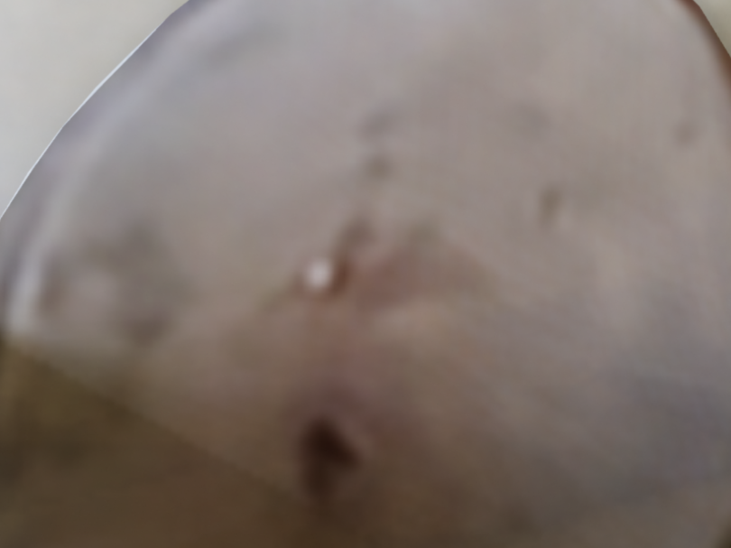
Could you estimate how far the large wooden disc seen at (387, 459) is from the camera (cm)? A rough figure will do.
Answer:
7 cm.
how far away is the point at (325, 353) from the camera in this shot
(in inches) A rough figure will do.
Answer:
3 in.
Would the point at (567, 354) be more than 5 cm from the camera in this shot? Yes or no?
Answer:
Yes.
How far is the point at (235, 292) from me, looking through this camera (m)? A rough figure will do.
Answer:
0.07 m.
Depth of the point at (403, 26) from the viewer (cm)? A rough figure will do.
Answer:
8 cm.
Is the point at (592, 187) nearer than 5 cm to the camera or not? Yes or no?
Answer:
No.
